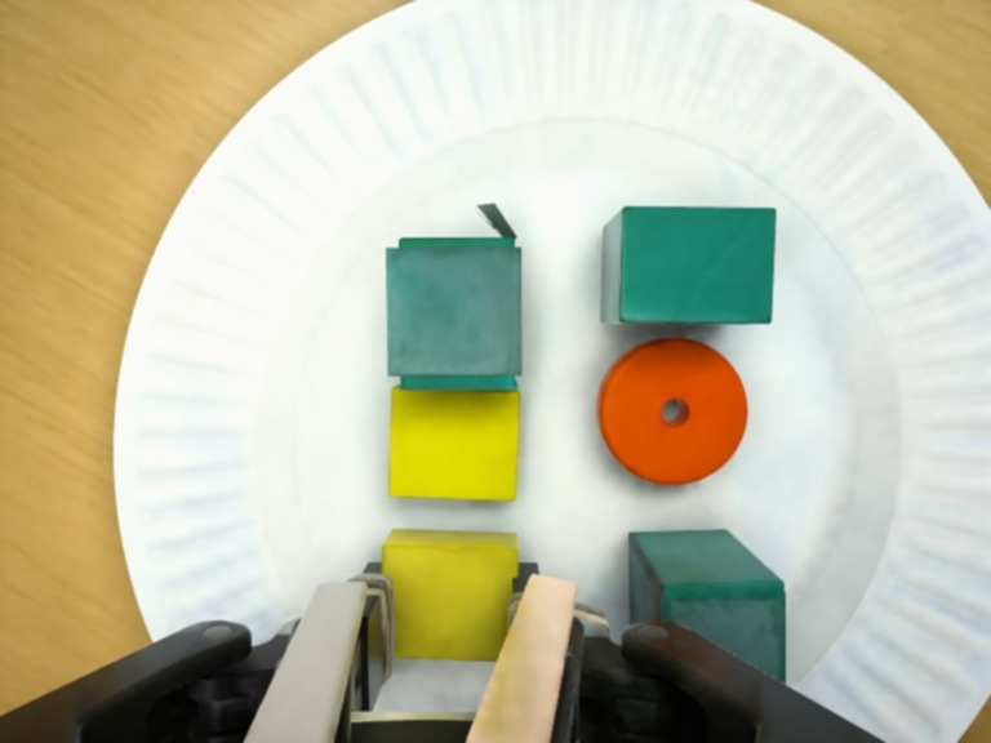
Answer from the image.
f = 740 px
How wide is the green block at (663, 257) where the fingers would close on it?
2.5 cm.
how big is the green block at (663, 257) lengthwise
4.0 cm.
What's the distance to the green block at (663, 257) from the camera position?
15.8 cm.
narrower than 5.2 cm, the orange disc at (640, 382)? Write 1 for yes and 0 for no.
1
